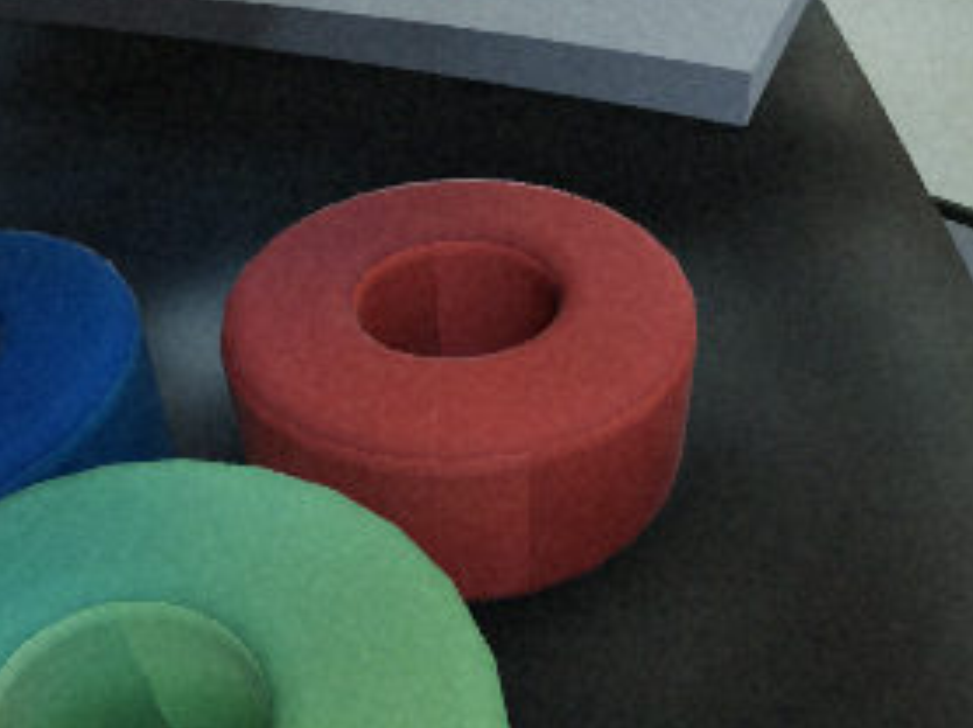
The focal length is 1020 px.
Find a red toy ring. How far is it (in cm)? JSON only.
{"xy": [544, 446], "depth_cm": 6.0}
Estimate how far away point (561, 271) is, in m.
0.076
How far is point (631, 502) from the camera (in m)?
0.068
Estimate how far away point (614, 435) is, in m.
0.063
